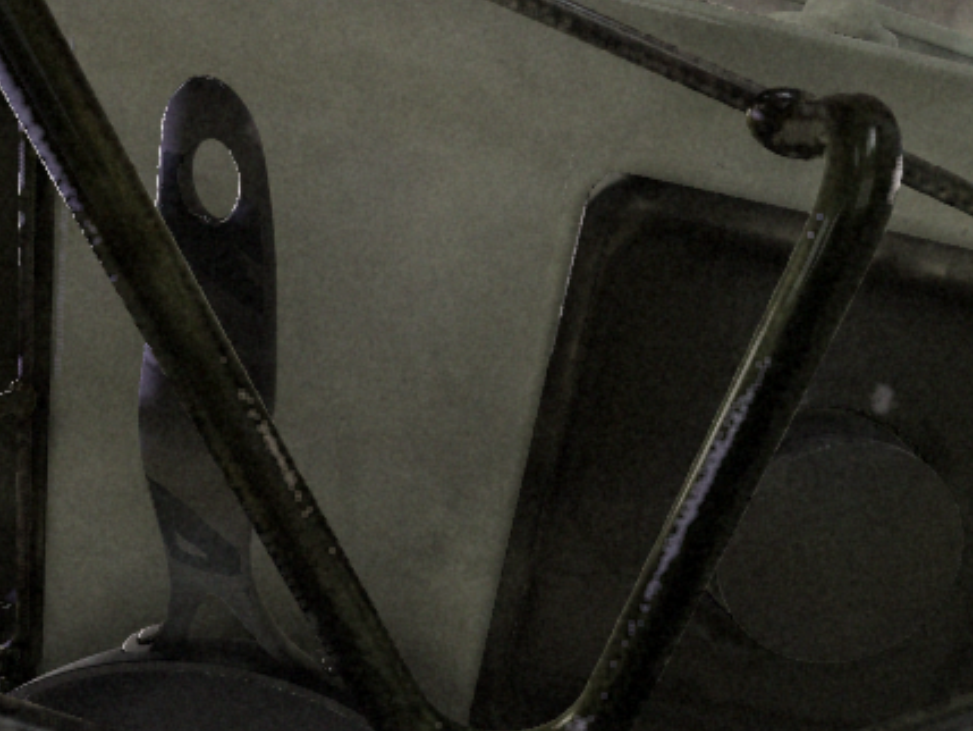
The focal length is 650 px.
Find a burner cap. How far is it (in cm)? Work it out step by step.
Pixel: (867, 521)
Edges: (792, 658), (900, 447)
Apparent span = √((900 − 792)² + (658 − 447)²) = 237 px
Actual span ≈ 8.6 cm
Depth = focal length × actual span / apparent span = 650 × 8.6 / 237 = 23.6 cm
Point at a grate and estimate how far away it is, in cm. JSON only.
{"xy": [96, 182], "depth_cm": 6.1}
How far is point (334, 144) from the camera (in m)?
0.203
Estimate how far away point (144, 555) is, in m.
0.237
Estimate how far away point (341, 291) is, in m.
0.214
